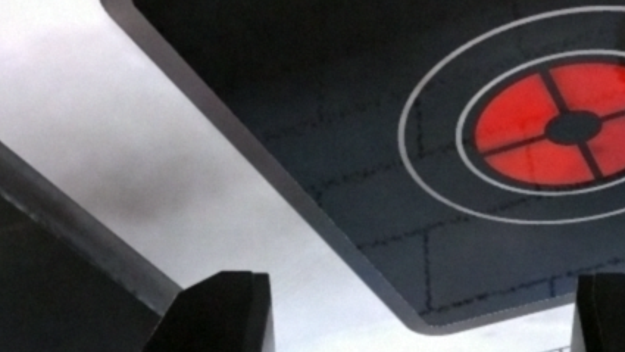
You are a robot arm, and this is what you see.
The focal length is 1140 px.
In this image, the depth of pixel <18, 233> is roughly 44.1 cm.
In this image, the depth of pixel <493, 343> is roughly 39.7 cm.
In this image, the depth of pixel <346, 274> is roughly 35.6 cm.
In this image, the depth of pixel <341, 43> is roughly 26.3 cm.
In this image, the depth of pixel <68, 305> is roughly 42.9 cm.
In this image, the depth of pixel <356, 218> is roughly 32.3 cm.
